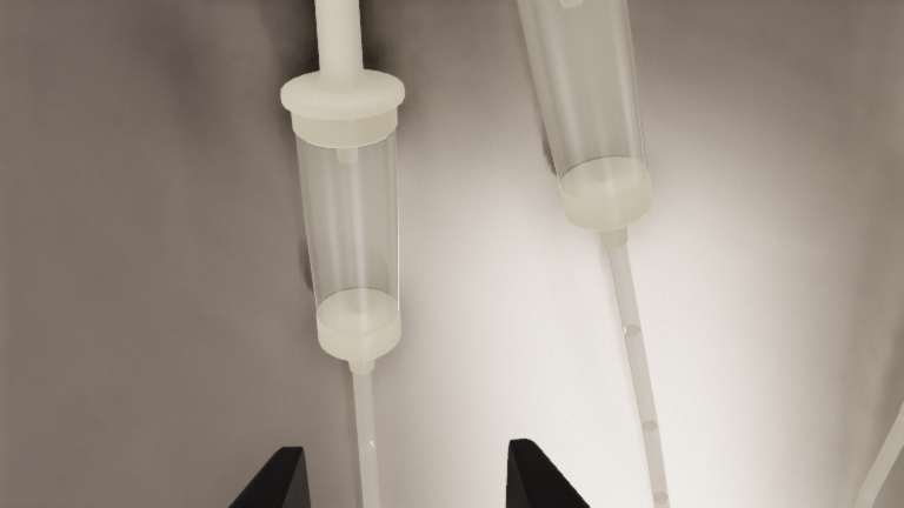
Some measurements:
forward gap from the fingertips along the gripper's pointing direction to the spot at pixel (93, 107) (mm) = 45
Aim at the spot at pixel (504, 19) image vertical direction = up
the spot at pixel (824, 7) fingertip range (mm) = 94
